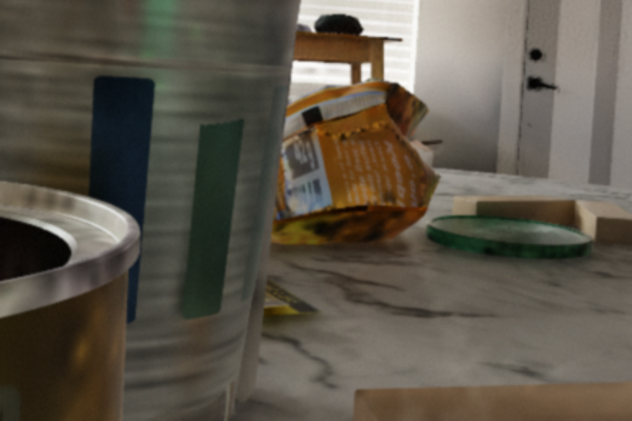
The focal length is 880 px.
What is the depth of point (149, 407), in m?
0.180
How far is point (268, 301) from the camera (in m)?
0.300
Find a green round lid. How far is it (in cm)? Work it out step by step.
Pixel: (507, 234)
Opposite edges: (425, 228), (593, 245)
Size in the image = √((593 − 425)² + (245 − 228)²) = 169 px
Actual size ≈ 8.6 cm
Distance = focal length × actual size / size in the image = 880 × 8.6 / 169 = 44.8 cm
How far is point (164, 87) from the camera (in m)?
0.170
